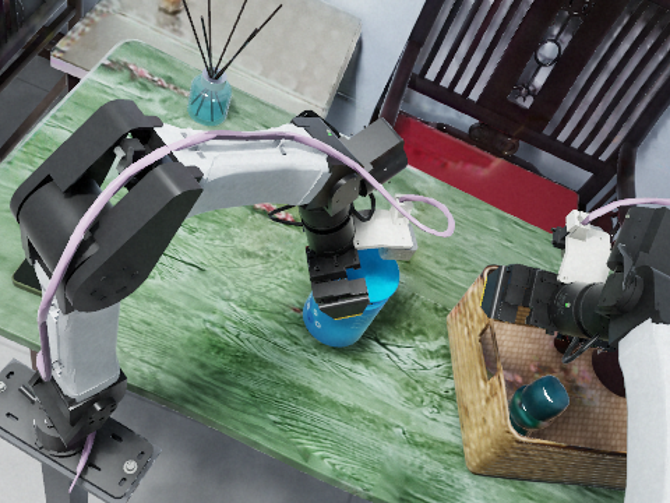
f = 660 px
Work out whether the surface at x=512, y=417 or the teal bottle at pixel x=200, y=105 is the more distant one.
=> The teal bottle at pixel x=200, y=105
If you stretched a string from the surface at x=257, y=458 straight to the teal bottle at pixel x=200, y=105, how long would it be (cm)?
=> Around 89.8 centimetres
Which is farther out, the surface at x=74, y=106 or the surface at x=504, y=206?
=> The surface at x=504, y=206
